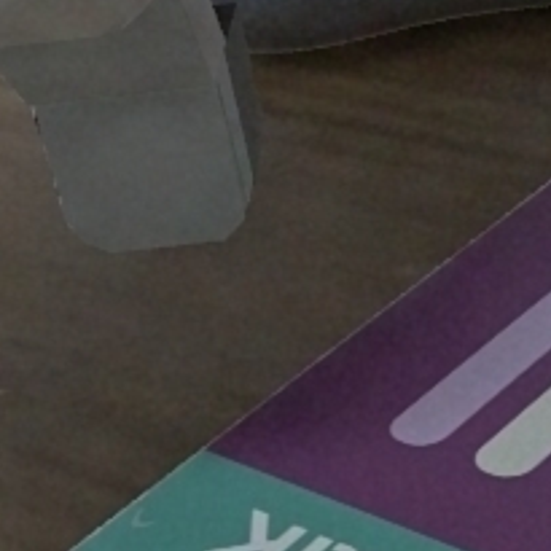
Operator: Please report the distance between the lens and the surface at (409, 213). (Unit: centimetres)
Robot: ~33.9 centimeters
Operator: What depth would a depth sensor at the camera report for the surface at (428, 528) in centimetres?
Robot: ~23.6 centimeters
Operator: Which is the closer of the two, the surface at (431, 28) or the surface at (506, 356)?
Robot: the surface at (506, 356)
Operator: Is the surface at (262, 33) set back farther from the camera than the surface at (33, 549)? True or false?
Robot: true
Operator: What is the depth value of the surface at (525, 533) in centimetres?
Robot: ~23.4 centimeters
